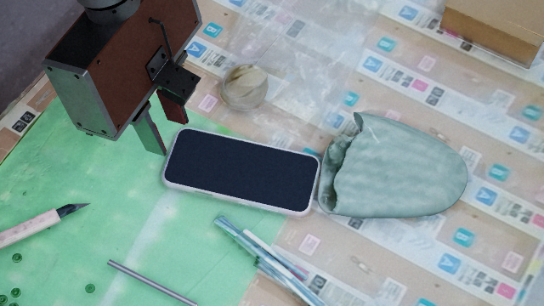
How far does the pale blue rod located at (248, 235) lie from the point of view of this shot? Answer in a sentence.
Answer:
The z-distance from the camera to the pale blue rod located at (248, 235) is 90.7 centimetres.
What's the 3D distance the pale blue rod located at (248, 235) to the silver metal rod located at (184, 298)? Answer in a sentence.
Answer:
The straight-line distance between the pale blue rod located at (248, 235) and the silver metal rod located at (184, 298) is 9.7 centimetres.
Can you measure the pink utility knife located at (14, 235) to the black smartphone located at (216, 163)? Answer in a sentence.
Answer:
Going straight from the pink utility knife located at (14, 235) to the black smartphone located at (216, 163) covers 22.5 centimetres.
Tell which is farther away: pixel (499, 50) or the pink utility knife located at (14, 235). Answer in a sentence.
Answer:
Of the two, pixel (499, 50) and the pink utility knife located at (14, 235), the farther is pixel (499, 50).
